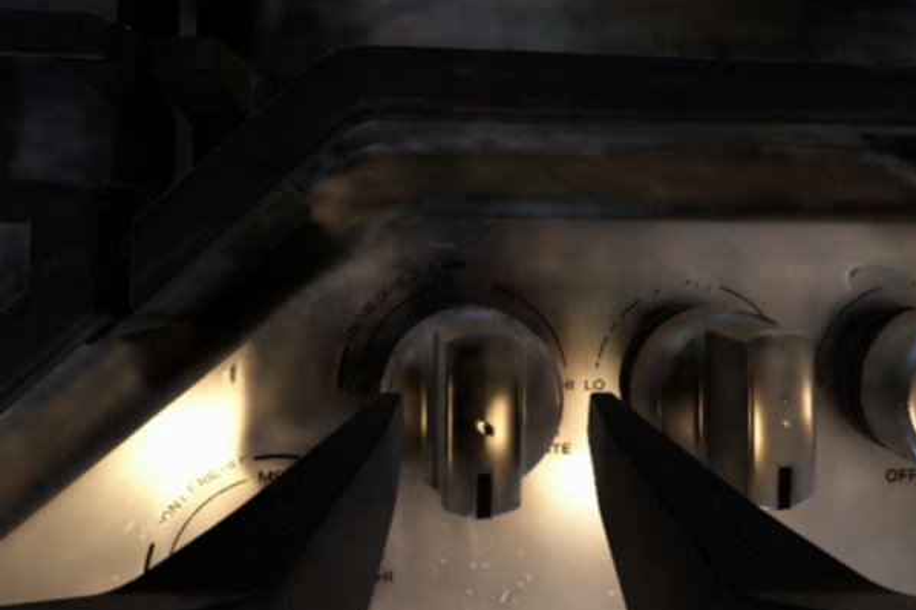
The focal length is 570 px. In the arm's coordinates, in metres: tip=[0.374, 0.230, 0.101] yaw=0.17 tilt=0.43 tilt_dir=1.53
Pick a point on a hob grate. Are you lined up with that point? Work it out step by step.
Hob grate: at (193, 216)
Spot straight below the gripper: (489, 402)
Gap right in the picture ≈ -0.061 m
Gap up in the picture ≈ 0.040 m
Picture right, in the arm's axes = (cos(yaw), sin(yaw)) = (cos(0.17), sin(0.17)) = (0.986, 0.169)
Picture up, in the arm's axes = (-sin(yaw), cos(yaw)) = (-0.169, 0.986)
Move = gap right × picture right + gap up × picture up = -0.061 × (0.986, 0.169) + 0.040 × (-0.169, 0.986) = (-0.067, 0.029) m
New position = tip + move = (0.374, 0.230) + (-0.067, 0.029) = (0.307, 0.259) m
Distance to move = √((-0.067)² + 0.029²) = 0.073 m
Lined up (within 0.02 m)? 0.073 ≥ 0.02, so no
